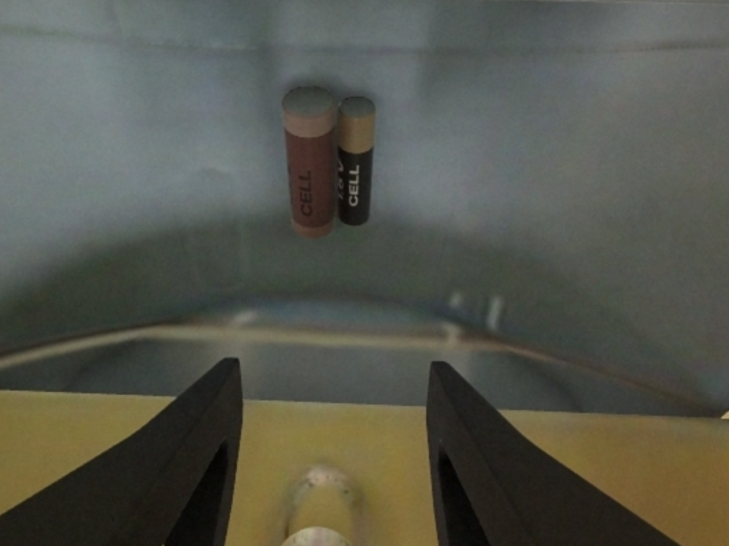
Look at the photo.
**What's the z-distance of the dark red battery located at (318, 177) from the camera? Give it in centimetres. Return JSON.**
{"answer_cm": 17}

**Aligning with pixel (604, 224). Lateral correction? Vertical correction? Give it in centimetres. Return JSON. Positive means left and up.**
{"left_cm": -7, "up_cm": 1}

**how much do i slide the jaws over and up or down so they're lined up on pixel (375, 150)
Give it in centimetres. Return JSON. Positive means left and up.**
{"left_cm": -1, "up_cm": 2}

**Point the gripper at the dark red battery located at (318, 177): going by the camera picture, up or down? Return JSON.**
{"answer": "up"}

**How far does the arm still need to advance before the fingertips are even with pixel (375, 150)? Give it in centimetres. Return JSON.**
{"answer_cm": 8}

